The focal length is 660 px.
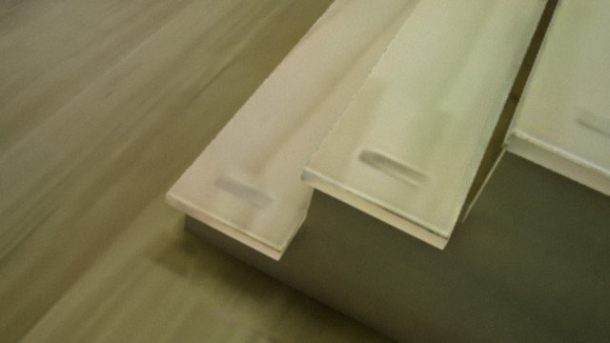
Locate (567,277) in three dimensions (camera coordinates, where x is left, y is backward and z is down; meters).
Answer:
(-0.106, -0.267, 0.043)

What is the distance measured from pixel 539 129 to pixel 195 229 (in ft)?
0.68

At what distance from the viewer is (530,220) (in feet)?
0.84

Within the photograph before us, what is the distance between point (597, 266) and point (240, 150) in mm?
182

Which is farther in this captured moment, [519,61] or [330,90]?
[330,90]

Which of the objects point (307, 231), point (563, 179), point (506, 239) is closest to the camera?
point (563, 179)

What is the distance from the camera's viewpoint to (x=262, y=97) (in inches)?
14.96

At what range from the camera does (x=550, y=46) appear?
0.813 feet

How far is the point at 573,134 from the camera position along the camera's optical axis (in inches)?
8.51

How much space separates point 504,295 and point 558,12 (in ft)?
0.40

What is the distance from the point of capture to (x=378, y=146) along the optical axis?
28.4 centimetres

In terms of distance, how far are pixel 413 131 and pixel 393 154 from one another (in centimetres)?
1.9

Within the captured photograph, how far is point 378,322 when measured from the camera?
346 millimetres

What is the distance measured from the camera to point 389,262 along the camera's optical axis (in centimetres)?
31.0

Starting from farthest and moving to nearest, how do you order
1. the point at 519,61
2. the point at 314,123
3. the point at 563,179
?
1. the point at 314,123
2. the point at 519,61
3. the point at 563,179

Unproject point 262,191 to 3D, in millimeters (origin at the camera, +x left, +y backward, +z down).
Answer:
(22, -335, 10)

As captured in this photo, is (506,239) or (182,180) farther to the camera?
(182,180)

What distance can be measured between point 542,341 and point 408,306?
0.209 ft

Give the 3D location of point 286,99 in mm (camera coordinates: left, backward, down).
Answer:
(11, -382, -42)

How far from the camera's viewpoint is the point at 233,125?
1.185ft

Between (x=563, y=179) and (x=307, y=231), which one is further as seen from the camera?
(x=307, y=231)

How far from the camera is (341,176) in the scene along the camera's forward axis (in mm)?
269

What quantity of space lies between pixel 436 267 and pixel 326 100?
0.13 meters
